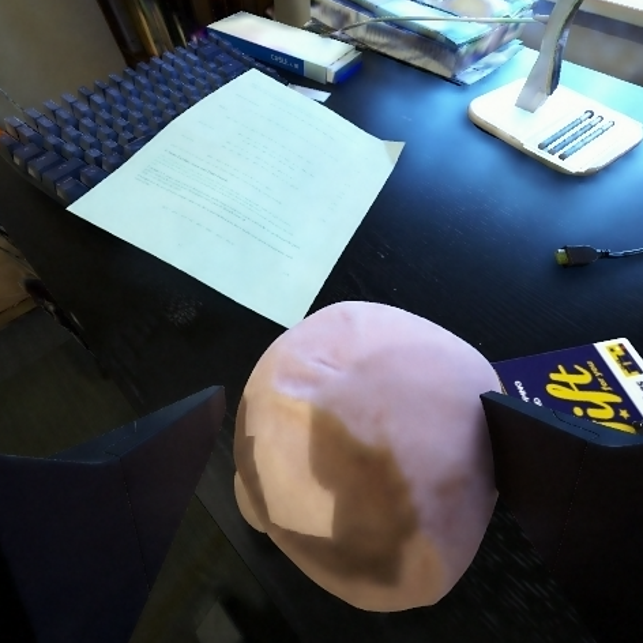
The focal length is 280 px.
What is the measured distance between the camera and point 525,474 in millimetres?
74

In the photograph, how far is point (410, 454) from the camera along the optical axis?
0.247 ft

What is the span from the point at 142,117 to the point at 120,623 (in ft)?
1.318

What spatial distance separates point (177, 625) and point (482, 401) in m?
0.992

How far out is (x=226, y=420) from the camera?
196 millimetres

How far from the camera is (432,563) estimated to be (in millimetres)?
70

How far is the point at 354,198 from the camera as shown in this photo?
0.304 metres

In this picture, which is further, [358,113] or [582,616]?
[358,113]

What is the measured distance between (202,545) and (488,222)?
3.152 feet

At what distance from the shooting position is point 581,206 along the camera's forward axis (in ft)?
1.014

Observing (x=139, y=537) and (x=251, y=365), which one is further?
(x=251, y=365)

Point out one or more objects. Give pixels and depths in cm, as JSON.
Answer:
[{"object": "stuffed octopus", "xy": [403, 443], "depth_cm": 7.7}, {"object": "keyboard", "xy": [130, 105], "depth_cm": 31.2}, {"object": "white lamp cord", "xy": [537, 18], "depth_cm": 33.3}, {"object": "white desk lamp", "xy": [518, 101], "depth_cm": 38.0}, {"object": "white paper sheet", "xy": [281, 184], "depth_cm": 29.1}]

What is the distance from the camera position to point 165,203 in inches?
10.09

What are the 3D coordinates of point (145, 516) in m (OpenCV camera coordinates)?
(-0.040, 0.044, 0.062)

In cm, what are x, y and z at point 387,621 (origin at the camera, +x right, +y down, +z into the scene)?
(3.6, 16.3, 14.9)

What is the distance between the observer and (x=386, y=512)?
0.072 meters

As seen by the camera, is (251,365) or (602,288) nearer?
(251,365)

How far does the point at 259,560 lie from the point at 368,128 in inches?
17.92
